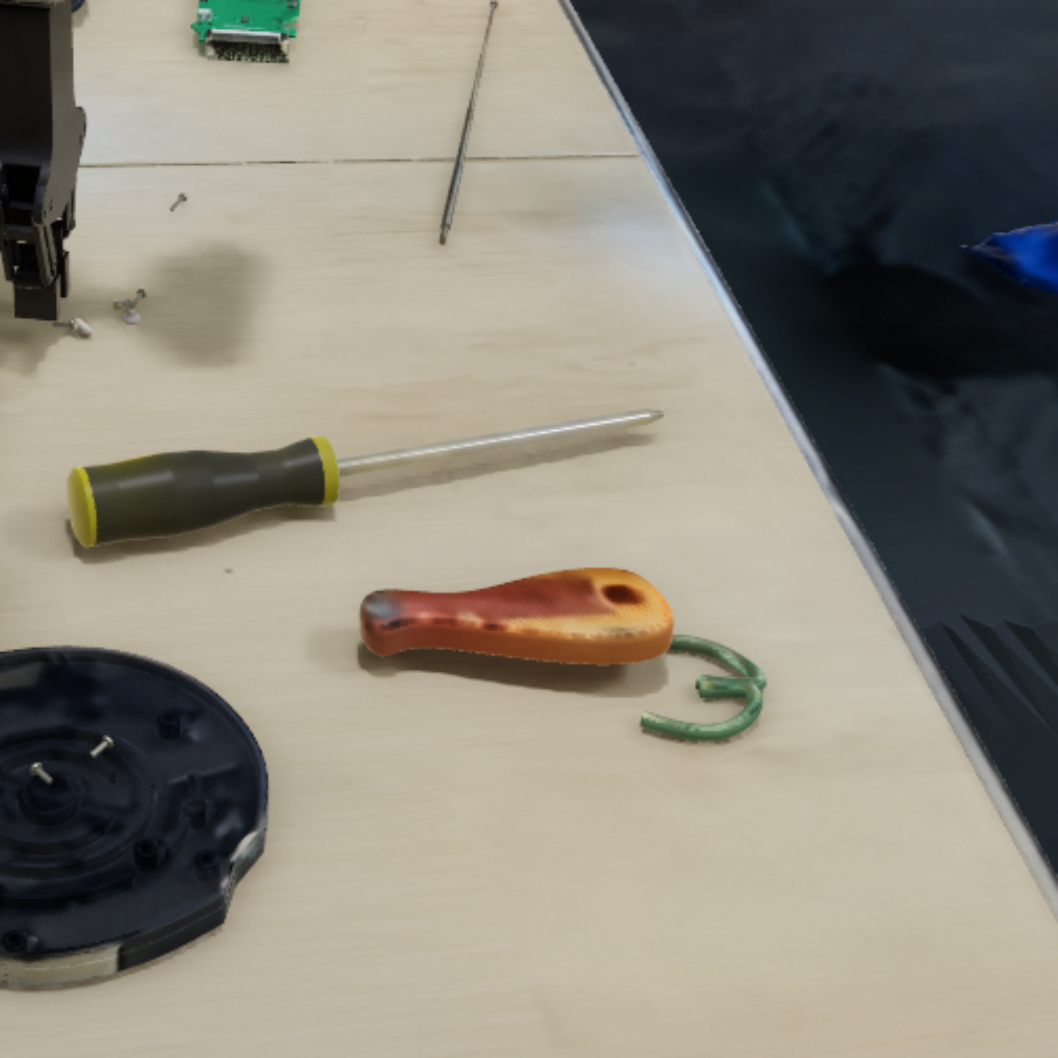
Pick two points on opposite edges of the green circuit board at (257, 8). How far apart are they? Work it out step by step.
Physical span ≈ 5.6 cm
Endpoints: (199, 6), (299, 11)
Apparent span = sqrt((299 - 199)^2 + (11 - 6)^2) = 100 px
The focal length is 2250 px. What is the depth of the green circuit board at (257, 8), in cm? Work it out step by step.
Distance = focal length * physical span / apparent span = 2250 * 5.6 / 100 = 126.0 cm
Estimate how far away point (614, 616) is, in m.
0.803
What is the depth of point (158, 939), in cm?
68.1
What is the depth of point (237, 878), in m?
0.712
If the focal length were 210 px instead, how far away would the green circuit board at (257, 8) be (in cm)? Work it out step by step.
Distance = focal length * physical span / apparent span = 210 * 5.6 / 100 = 11.8 cm
